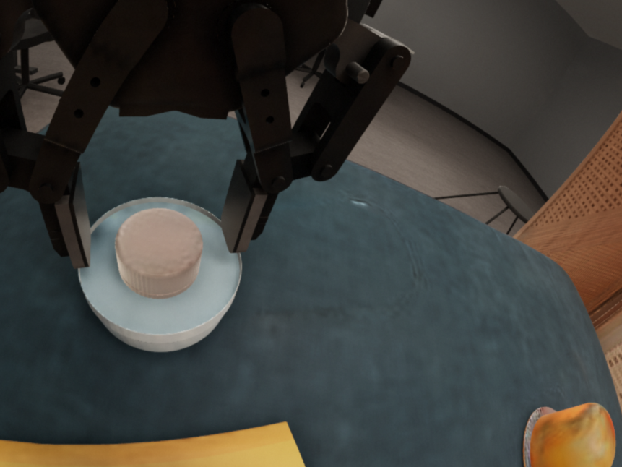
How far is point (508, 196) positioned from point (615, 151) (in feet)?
3.65

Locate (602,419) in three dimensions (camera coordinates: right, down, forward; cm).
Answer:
(20.9, 12.9, 12.4)

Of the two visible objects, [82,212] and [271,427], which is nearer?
[82,212]

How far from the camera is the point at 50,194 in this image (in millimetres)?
69

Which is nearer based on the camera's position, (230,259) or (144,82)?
(144,82)

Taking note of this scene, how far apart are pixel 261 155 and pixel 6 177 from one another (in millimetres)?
81

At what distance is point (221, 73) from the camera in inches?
2.84

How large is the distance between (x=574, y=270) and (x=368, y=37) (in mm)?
683

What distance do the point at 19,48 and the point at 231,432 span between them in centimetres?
191.3

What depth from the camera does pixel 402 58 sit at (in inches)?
3.40

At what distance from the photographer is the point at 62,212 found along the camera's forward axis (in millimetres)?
78

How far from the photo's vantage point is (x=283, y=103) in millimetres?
81

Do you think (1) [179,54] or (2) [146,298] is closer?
(1) [179,54]

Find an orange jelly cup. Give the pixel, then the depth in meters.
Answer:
(581,455), 0.111 meters

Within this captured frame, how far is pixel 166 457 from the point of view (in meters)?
0.09

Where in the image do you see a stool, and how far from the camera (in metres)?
(515, 200), 1.573 metres

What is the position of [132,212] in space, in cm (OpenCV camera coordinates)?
(-9.2, -1.1, 14.3)

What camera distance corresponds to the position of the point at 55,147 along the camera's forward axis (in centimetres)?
6.2

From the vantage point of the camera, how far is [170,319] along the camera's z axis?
116mm
